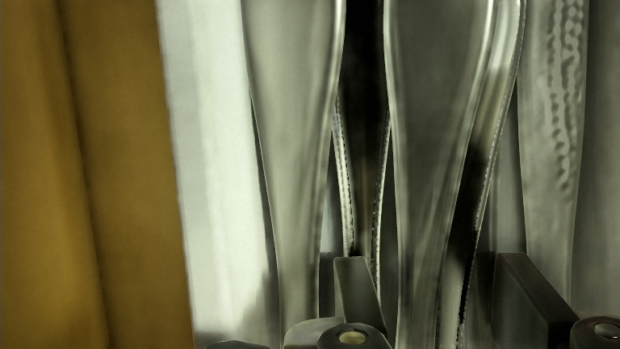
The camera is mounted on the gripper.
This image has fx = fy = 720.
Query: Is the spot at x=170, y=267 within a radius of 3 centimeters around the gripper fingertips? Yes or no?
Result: No.
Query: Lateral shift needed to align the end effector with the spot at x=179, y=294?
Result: 6 centimeters left.
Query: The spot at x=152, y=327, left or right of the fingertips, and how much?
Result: Approximately 7 centimeters left.
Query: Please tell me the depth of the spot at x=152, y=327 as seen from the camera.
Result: Looks like 18 centimeters.
